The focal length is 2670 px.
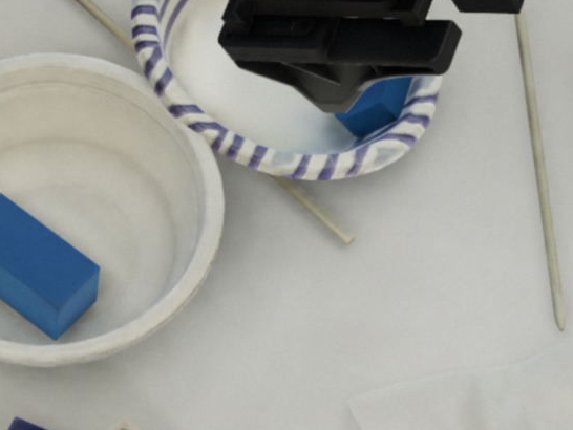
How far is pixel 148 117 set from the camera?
1.22 metres

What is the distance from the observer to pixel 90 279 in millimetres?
1200

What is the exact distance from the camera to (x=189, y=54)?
1.27 metres

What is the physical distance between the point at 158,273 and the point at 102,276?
0.088ft

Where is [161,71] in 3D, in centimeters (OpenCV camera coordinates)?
(-5.7, -6.5, 121.3)

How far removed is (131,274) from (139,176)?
48mm

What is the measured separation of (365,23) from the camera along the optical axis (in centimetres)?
105.7

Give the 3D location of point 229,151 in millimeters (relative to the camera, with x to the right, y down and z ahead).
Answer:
(-26, -29, 1204)

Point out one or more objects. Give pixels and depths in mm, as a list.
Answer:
- blue block (26, 278): 1193 mm
- stick (542, 186): 1265 mm

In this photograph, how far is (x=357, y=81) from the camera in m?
1.11

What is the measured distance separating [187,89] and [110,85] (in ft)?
0.17

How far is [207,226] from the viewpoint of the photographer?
3.882ft

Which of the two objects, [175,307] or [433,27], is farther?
[175,307]

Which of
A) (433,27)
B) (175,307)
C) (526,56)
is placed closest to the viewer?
(433,27)

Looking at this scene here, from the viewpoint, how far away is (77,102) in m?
1.24

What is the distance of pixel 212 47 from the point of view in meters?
1.28

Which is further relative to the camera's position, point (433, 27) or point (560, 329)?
point (560, 329)

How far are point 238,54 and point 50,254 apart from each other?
17.2cm
